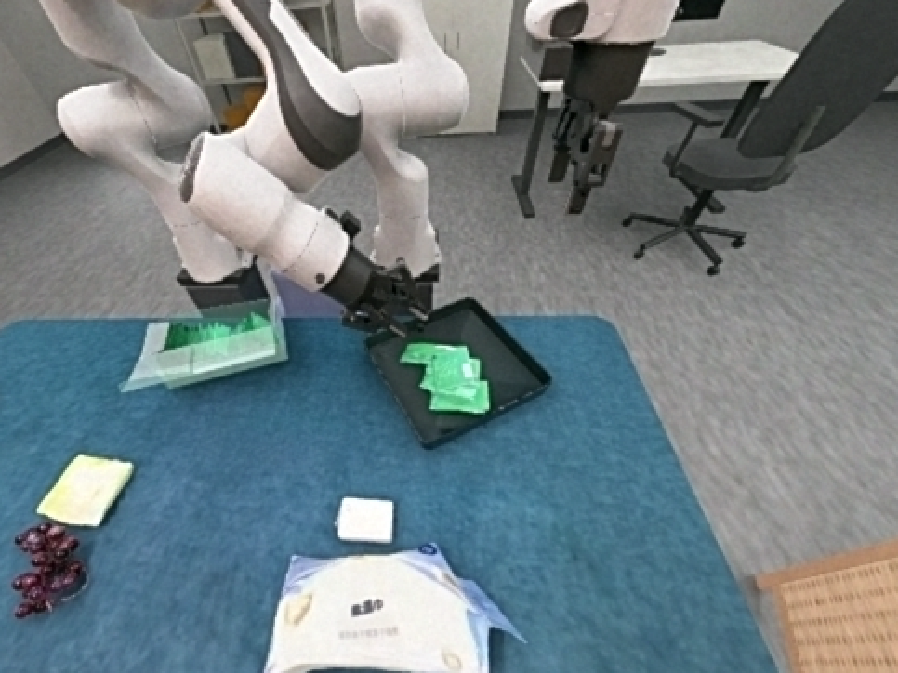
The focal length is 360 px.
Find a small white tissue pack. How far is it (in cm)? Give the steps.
Position in the image: (352, 525)
Opposite edges: (336, 518), (392, 522)
Apparent size = √((392 − 336)² + (522 − 518)²) = 56 px
Actual size ≈ 8.0 cm
Distance from the camera = focal length × actual size / apparent size = 360 × 8.0 / 56 = 51.4 cm
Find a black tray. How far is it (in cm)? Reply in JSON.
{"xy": [439, 428], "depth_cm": 62.3}
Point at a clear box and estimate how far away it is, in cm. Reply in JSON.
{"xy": [235, 350], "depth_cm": 62.8}
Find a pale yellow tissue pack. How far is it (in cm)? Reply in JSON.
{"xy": [90, 504], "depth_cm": 55.2}
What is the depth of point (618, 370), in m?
0.69
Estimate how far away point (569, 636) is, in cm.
43.8
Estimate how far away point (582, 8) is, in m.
0.32
